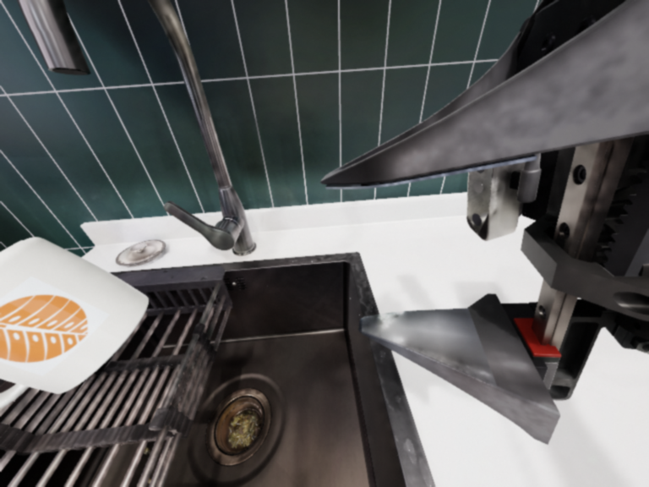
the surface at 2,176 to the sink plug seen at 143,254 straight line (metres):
0.288
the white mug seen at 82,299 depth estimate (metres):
0.165
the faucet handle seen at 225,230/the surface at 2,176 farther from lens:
surface at 2,176
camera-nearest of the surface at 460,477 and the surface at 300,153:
surface at 460,477
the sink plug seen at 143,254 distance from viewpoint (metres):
0.470
